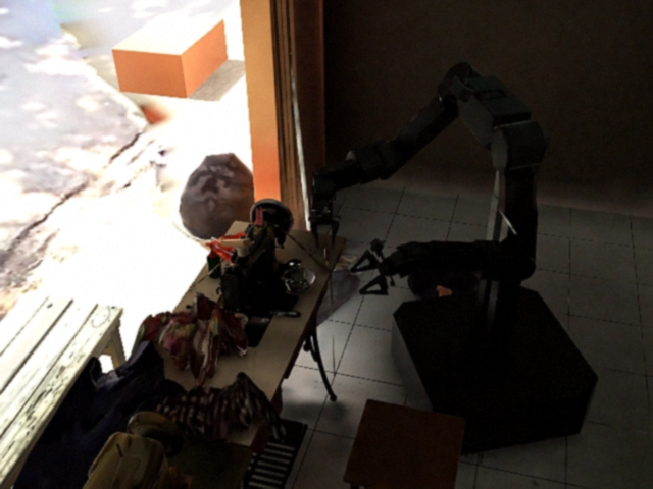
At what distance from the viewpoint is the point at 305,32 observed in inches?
121.62

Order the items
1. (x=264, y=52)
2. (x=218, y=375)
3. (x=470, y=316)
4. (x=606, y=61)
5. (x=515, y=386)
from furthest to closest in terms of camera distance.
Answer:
(x=606, y=61)
(x=264, y=52)
(x=470, y=316)
(x=515, y=386)
(x=218, y=375)

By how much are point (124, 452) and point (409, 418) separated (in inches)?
37.68

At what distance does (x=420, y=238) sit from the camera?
11.942 ft

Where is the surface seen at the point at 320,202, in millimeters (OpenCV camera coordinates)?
(-17, -131, 2232)

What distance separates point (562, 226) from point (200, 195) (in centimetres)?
189.5

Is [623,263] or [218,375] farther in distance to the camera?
[623,263]

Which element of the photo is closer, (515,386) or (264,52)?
(515,386)

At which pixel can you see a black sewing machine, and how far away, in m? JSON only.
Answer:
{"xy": [243, 285], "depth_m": 1.967}

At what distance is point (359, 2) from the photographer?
353.2 cm

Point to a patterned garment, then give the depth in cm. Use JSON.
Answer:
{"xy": [191, 337], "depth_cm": 184.1}

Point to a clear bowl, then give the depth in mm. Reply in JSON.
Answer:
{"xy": [299, 270], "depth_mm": 2180}

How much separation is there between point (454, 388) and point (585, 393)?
440mm

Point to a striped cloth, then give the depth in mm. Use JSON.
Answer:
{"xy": [202, 411], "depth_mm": 1678}

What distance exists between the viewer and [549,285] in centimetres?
331.9

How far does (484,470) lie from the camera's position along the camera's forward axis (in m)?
2.505

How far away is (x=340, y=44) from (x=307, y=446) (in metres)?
2.069

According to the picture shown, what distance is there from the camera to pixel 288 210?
2173 mm

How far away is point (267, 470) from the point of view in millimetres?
2417

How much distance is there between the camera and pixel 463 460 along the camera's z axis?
253.8 cm

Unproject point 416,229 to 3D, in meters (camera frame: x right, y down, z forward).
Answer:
(0.465, -0.076, 3.707)
